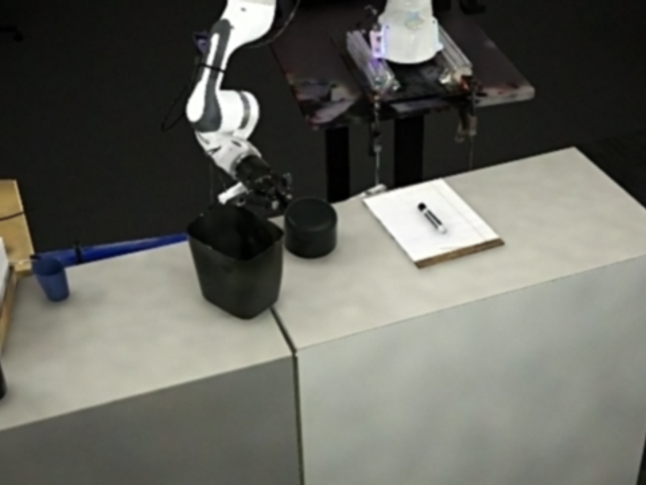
Input: What's the depth of the black trash bin near (244, 280) in this frame? No need to be exact.
Output: 216 cm
Input: Can you tell how far pixel (370, 49) is from the camera? No need to be exact.
Output: 287 cm
Input: Tell me the distance from the viewpoint to the black mug near (307, 222). No need to be exact.
Output: 236 cm
